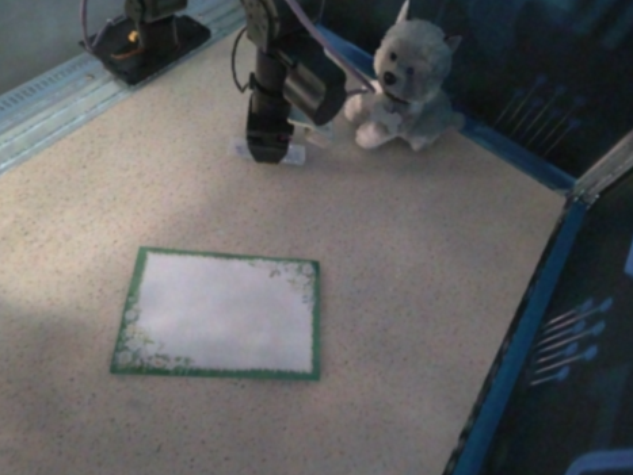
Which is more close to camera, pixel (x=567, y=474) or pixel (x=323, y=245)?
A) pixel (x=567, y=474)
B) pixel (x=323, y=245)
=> A)
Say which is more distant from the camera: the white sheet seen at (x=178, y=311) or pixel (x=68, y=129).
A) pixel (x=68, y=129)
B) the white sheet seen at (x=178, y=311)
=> A)
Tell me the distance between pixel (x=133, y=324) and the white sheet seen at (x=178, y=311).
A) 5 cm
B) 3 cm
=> A)
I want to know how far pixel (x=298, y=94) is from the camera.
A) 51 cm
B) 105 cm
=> A)
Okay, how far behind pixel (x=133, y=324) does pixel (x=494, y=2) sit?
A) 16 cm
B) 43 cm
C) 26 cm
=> A)
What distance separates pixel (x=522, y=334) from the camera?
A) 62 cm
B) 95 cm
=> A)
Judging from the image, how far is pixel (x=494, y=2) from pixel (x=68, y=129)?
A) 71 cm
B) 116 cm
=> A)
